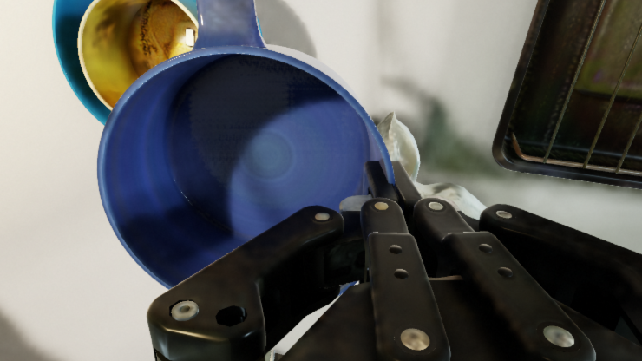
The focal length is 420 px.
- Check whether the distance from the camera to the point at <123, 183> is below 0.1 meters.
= no
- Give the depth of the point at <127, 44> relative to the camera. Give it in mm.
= 257
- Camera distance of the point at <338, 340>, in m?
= 0.08
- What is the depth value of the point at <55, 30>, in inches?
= 9
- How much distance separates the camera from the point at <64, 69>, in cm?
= 24
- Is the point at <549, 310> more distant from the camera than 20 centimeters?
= no
